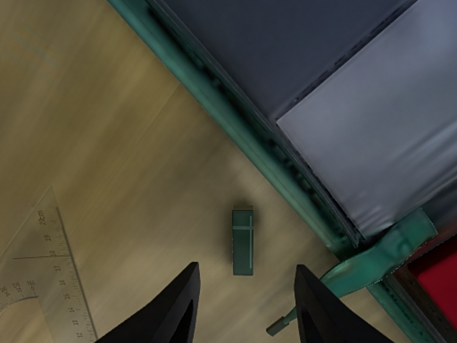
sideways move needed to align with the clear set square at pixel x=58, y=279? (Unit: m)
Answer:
left 0.114
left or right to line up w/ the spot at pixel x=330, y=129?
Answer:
right
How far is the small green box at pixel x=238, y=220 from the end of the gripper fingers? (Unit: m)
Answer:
0.030
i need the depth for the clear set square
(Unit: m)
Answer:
0.151
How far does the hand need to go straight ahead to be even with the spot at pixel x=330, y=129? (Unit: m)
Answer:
0.021
